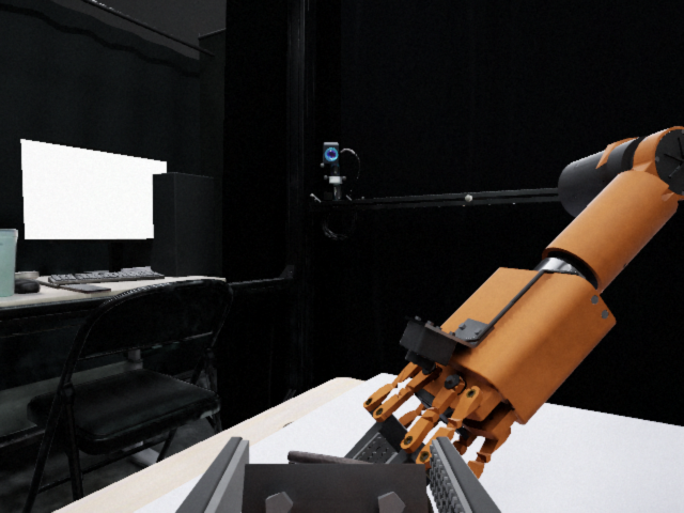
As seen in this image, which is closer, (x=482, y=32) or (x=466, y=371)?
(x=466, y=371)

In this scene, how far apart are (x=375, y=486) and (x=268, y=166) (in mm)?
1748

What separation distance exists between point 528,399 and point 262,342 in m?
1.62

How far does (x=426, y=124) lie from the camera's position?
63.93 inches

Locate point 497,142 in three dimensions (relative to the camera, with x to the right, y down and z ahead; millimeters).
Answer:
(512, -375, 1514)

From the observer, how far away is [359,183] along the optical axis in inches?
71.48

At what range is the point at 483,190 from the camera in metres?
1.51

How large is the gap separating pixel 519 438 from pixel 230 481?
55.5cm

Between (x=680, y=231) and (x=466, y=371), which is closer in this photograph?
(x=466, y=371)

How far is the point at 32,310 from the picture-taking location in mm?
1006

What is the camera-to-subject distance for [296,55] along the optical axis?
1.69 meters

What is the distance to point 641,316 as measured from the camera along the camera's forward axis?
127.1cm

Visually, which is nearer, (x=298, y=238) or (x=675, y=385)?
(x=675, y=385)

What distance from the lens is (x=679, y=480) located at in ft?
1.64

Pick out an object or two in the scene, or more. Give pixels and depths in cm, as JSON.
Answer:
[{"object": "folding chair", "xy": [135, 392], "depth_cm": 135.8}, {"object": "keyboard", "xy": [123, 277], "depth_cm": 154.2}, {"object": "mouse", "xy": [25, 289], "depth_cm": 123.5}]

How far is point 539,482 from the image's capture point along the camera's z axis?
49.9cm

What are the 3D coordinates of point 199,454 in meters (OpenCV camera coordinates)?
(-0.187, 0.260, 0.603)

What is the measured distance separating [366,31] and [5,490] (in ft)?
6.88
